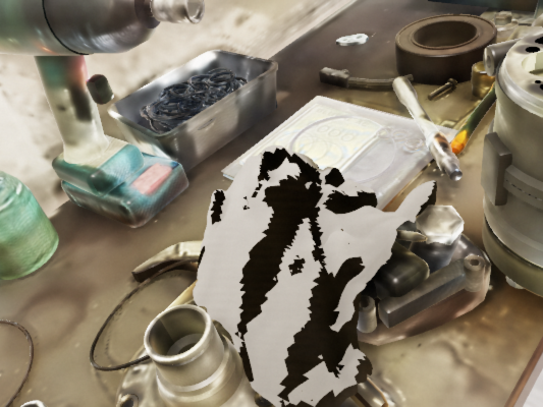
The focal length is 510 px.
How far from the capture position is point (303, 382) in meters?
0.26

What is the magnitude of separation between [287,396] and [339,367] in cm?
3.4

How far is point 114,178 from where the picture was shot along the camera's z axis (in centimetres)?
44.8

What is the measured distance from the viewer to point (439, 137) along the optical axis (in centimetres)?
43.0

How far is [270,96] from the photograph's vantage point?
54.1 centimetres

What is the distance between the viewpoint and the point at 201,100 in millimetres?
514

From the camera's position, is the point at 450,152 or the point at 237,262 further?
the point at 450,152

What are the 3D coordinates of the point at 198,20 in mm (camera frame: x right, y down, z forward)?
(-44, -108, 302)

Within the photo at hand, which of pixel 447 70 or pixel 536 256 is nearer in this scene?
pixel 536 256

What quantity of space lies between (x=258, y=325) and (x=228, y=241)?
0.178 ft

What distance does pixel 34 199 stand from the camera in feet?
1.41

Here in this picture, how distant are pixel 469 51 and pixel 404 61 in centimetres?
6.5

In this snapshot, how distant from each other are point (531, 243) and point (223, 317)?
180 millimetres

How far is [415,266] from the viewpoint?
0.951 feet

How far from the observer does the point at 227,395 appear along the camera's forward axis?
0.27 metres

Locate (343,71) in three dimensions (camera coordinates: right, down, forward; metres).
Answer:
(0.080, -0.147, 0.565)

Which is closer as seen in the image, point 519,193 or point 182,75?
point 519,193
